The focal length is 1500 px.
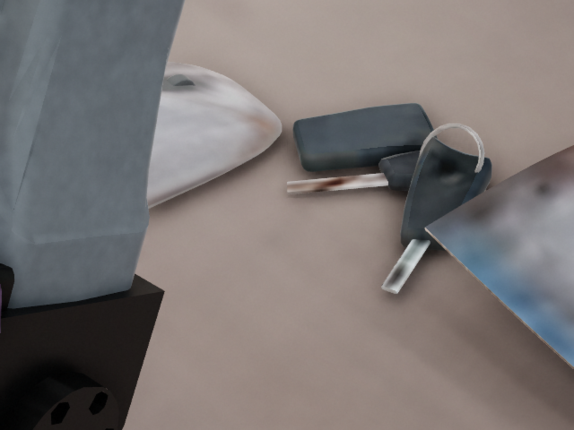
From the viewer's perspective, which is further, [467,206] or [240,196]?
[240,196]

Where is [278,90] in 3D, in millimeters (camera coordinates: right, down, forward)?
(-4, -57, 683)

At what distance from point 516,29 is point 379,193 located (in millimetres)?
137

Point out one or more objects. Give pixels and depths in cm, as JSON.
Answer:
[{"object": "keys", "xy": [409, 144], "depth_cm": 63.4}]

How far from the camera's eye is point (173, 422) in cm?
53.6

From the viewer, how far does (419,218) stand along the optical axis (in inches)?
23.50

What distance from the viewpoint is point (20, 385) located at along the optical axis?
35.0 cm

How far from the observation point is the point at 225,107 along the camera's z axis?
63.2 centimetres

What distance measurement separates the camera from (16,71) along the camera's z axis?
32.9cm

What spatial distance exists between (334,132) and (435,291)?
0.10 m

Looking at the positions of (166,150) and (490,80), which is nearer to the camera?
(166,150)

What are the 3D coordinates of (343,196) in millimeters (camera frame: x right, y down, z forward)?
(23, -8, 625)

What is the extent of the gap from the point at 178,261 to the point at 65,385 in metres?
0.24

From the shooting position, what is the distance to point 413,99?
67.3 centimetres

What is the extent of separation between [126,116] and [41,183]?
0.03 metres

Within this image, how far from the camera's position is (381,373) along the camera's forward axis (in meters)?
0.55

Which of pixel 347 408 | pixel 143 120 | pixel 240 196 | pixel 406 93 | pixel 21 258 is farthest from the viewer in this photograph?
pixel 406 93

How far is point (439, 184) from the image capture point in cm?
61.2
